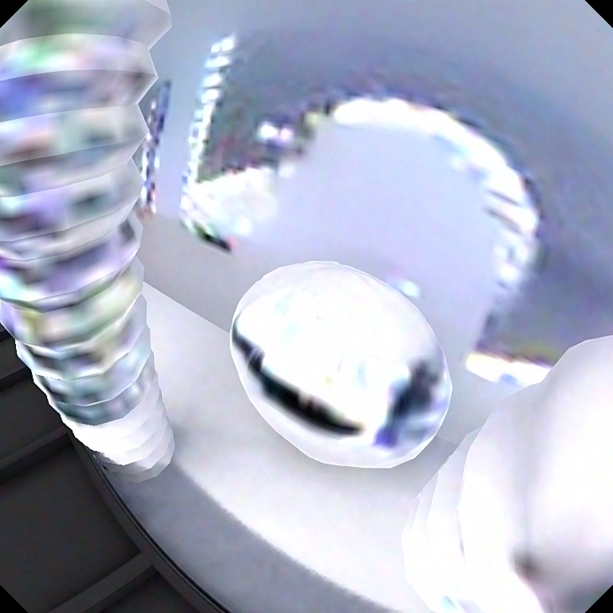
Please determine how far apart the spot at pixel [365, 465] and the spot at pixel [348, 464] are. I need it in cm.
1.2 cm.
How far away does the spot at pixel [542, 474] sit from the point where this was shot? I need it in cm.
2.8 cm.
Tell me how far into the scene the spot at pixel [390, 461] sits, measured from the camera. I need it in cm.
16.5 cm.
